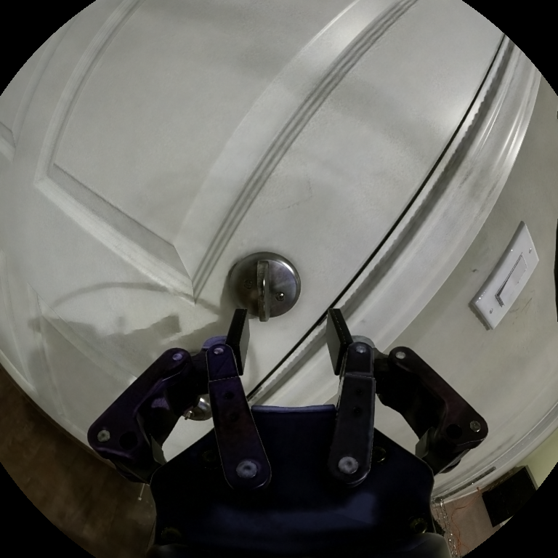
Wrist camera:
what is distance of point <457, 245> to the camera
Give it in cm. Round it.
16 cm
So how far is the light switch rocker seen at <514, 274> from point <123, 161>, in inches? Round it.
17 in
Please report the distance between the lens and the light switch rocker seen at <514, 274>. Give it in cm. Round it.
17 cm
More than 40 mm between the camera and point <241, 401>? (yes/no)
Yes
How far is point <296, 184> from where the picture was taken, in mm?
171 mm
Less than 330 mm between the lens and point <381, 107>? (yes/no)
Yes
